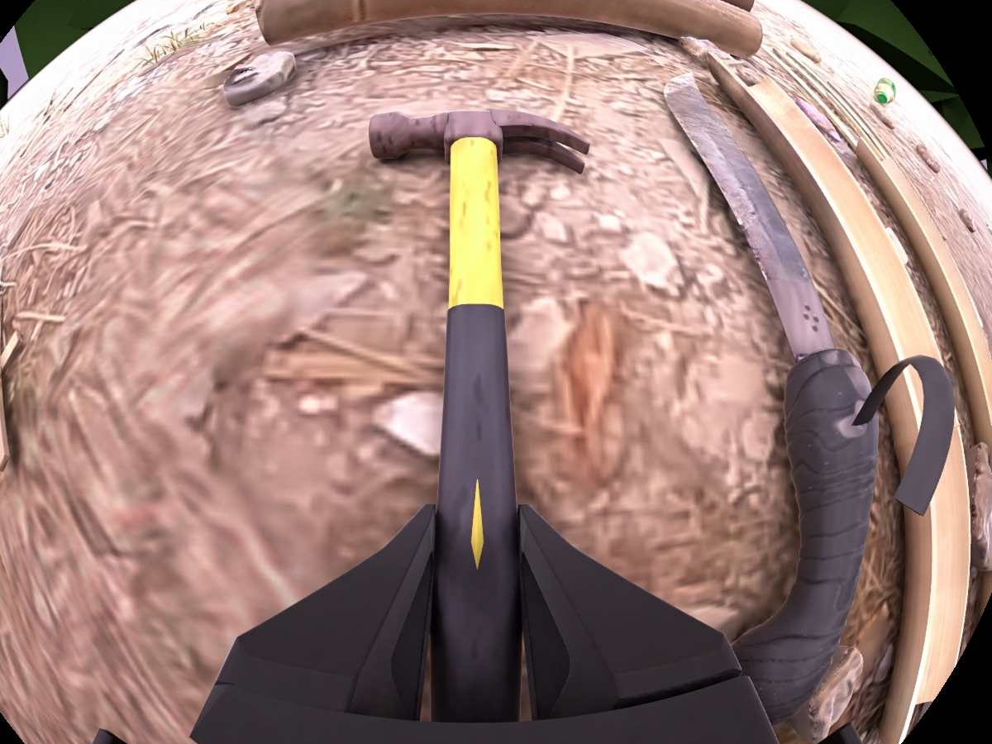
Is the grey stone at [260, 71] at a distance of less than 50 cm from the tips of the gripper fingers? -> yes
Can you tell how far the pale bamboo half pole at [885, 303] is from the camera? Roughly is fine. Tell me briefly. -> 14 cm or so.
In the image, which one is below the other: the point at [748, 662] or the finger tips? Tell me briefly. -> The point at [748, 662] appears below the finger tips in the image.
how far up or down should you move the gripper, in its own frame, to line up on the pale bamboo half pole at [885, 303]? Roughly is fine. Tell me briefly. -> Jog 7 cm up.
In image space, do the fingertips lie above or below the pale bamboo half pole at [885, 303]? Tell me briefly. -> The fingertips appear below the pale bamboo half pole at [885, 303] in the picture.
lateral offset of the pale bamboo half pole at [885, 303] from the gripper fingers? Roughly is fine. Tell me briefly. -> Estimate: 27 cm right.
